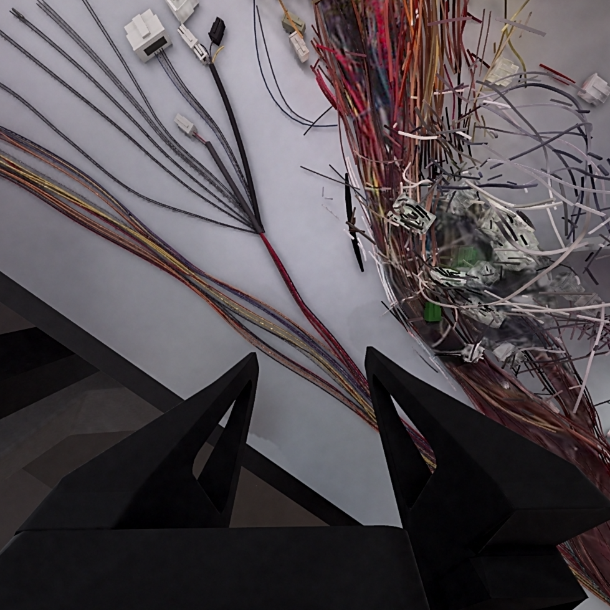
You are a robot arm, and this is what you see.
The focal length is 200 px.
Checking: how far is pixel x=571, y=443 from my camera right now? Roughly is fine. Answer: Approximately 0.25 m
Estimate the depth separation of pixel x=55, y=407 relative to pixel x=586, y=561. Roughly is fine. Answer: Approximately 0.27 m
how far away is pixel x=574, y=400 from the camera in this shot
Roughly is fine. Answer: Approximately 0.25 m
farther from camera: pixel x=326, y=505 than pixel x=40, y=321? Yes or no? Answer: Yes
